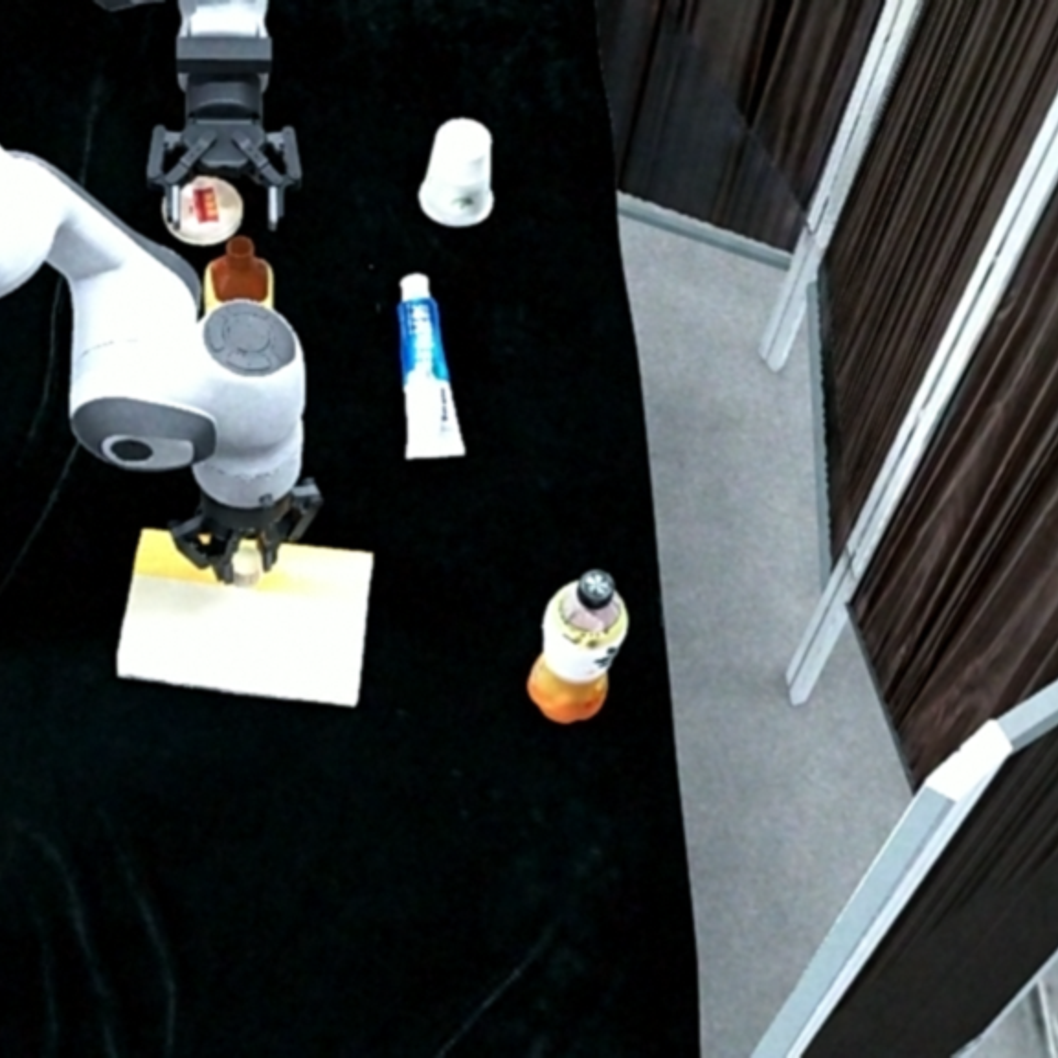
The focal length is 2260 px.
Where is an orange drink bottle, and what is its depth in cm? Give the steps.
Pixel: (579, 682)
Edges: (544, 644), (611, 662)
Span in the image = √((611 - 544)² + (662 - 644)²) = 69 px
True span ≈ 6.0 cm
Depth = focal length × true span / span in the image = 2260 × 6.0 / 69 = 196.5 cm
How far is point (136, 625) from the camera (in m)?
2.017
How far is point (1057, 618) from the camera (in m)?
2.105
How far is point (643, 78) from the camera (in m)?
2.783
